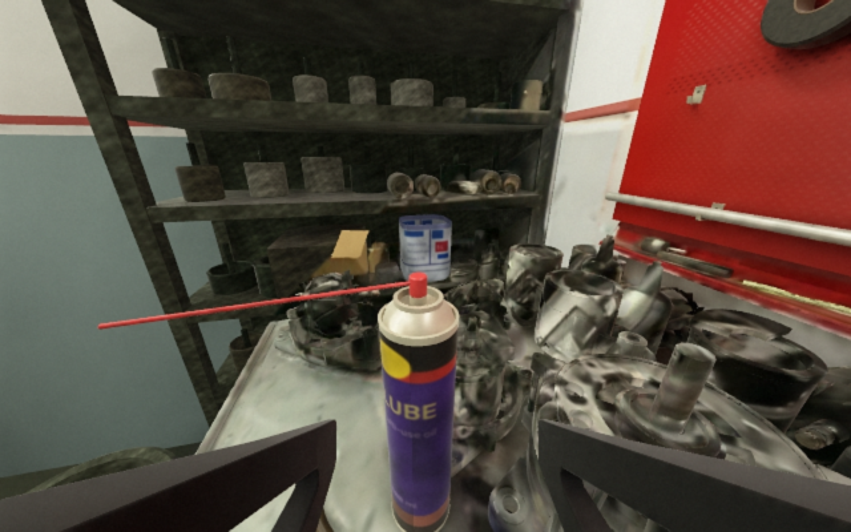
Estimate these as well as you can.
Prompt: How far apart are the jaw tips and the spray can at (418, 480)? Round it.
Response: roughly 13 centimetres

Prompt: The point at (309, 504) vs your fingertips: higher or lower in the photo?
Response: The point at (309, 504) is lower in the photo.

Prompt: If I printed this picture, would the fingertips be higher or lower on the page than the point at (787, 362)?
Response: In the picture, the fingertips appear lower than the point at (787, 362).

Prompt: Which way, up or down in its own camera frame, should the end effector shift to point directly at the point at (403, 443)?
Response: Shift down.

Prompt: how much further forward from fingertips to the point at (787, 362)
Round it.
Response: About 14 centimetres, forward only.

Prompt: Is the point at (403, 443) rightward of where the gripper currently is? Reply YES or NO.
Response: NO

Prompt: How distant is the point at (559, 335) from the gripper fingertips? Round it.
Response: The point at (559, 335) is 28 centimetres away.

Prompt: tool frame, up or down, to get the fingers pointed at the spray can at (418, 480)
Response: It's down in the gripper's frame.

